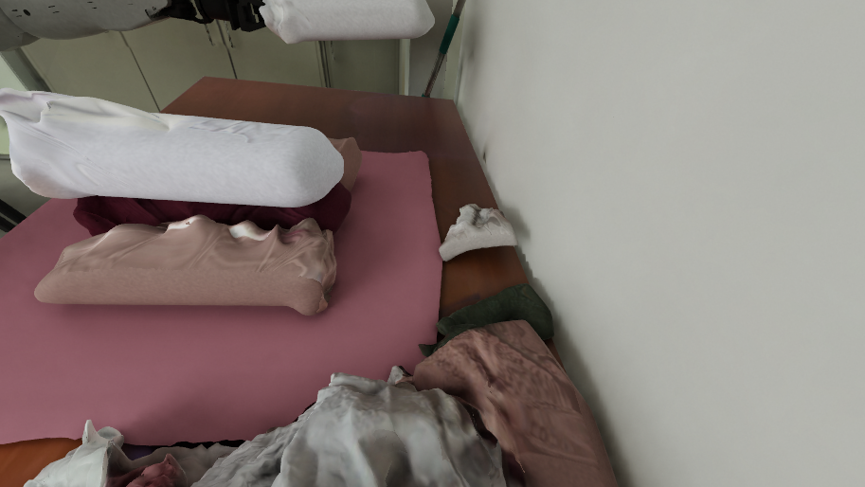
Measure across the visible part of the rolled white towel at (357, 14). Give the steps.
Physical size ≈ 35.8 cm
Edge pixels: (261, 14), (432, 14)
Size in pixels = 432 - 261 = 171 px
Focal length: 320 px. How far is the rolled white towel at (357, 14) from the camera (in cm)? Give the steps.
Distance = focal length · physical size / size in pixels = 320 · 35.8 / 171 = 67.0 cm
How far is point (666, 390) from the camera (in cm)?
29.4
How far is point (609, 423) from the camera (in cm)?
37.1
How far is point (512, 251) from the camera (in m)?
0.591
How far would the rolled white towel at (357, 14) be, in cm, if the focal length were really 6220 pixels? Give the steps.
Distance = focal length · physical size / size in pixels = 6220 · 35.8 / 171 = 1302.2 cm
